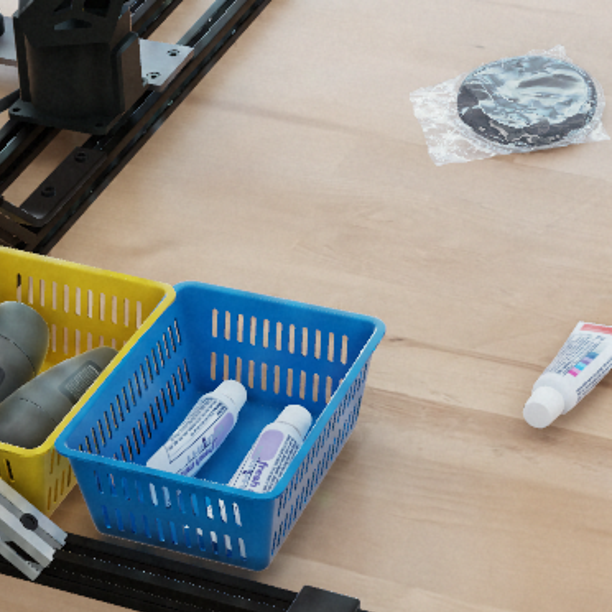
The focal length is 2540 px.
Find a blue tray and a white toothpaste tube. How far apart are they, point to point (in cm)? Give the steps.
Blue tray: pixel (285, 502), depth ~ 117.7 cm
White toothpaste tube: pixel (579, 379), depth ~ 127.0 cm
Offset in the image plane ~ 16.5 cm
Depth offset = 127.0 - 117.7 = 9.3 cm
Straight-line distance = sqrt(offset in the image plane**2 + depth offset**2) = sqrt(16.5**2 + 9.3**2) = 18.9 cm
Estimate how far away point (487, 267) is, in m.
1.388
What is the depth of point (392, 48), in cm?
159.4
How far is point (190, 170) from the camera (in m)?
1.492
